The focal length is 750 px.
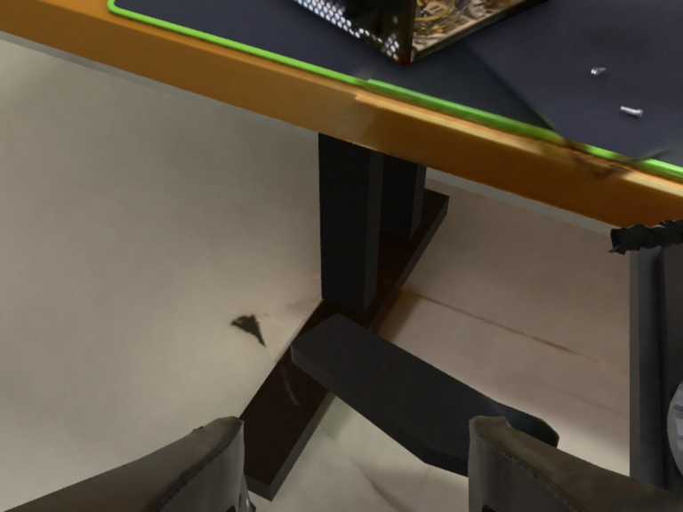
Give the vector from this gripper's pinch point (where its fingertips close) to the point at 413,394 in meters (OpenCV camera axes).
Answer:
(0.043, 0.057, 0.361)

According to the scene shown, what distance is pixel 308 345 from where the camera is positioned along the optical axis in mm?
497

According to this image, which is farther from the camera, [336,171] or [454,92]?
[336,171]

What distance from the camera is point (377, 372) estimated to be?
19.02 inches

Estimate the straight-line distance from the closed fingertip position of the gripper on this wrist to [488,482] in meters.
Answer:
0.023

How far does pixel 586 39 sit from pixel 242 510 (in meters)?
0.431

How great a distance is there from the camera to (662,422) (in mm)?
256

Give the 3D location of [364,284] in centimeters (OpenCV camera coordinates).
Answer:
(3.7, 4.7, 122.3)

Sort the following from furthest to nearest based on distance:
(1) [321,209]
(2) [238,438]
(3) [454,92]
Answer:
(1) [321,209] > (3) [454,92] > (2) [238,438]

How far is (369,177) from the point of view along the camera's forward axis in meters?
1.059

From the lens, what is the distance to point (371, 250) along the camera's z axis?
1.191 m

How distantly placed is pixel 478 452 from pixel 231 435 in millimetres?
33

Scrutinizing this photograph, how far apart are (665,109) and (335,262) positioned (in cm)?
83.4

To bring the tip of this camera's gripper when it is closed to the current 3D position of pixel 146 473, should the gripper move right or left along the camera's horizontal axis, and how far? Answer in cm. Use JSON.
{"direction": "left", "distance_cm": 2.2}

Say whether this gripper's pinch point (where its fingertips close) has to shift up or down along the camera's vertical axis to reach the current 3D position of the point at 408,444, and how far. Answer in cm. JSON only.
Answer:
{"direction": "down", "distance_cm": 8.6}

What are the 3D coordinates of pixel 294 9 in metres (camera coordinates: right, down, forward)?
(-0.030, -0.158, 0.483)

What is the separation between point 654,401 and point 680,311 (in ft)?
0.126

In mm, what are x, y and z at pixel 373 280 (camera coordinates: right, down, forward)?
(53, 41, 1262)

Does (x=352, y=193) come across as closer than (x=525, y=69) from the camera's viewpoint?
No

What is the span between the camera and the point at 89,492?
6.7 cm

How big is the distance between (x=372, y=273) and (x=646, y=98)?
0.839m

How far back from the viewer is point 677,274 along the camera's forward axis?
294 millimetres

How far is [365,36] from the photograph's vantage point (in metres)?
0.447

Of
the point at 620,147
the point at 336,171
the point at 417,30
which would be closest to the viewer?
the point at 620,147

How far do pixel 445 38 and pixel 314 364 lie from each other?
8.59 inches

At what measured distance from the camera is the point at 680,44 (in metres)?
0.462

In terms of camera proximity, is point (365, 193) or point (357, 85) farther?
point (365, 193)
